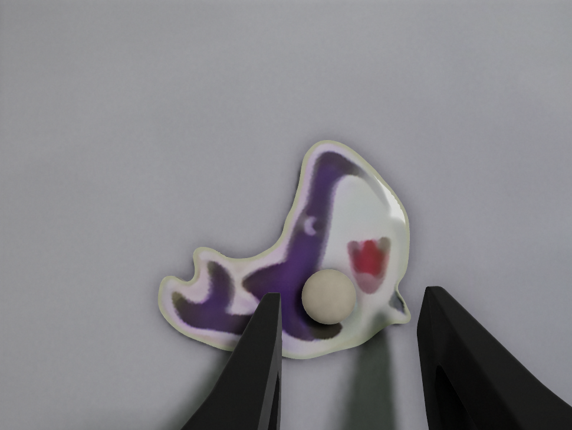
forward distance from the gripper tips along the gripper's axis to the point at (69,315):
0.6in
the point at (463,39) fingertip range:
3.3in
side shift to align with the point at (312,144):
0.3in left
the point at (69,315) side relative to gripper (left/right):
Left
